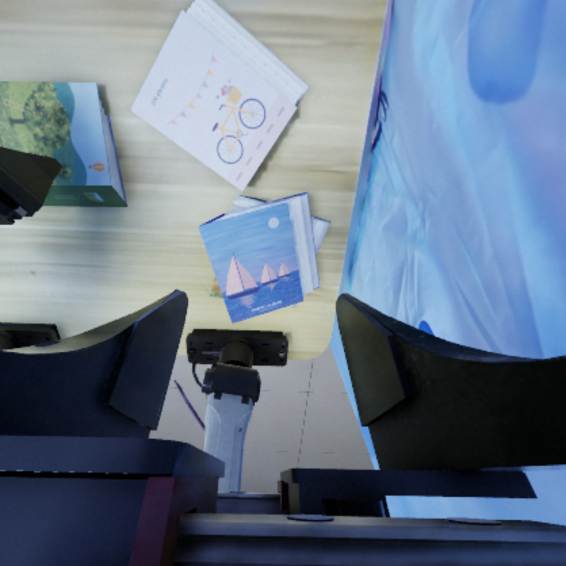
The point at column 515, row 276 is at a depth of 7 in.
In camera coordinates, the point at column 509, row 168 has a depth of 7 in.
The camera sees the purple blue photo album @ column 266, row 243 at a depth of 15 in.
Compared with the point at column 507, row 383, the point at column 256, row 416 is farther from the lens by 66 in.
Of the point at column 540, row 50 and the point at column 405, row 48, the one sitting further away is the point at column 405, row 48.
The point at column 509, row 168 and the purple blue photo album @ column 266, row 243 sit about 11 in from each other.
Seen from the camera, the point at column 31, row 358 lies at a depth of 2 in.
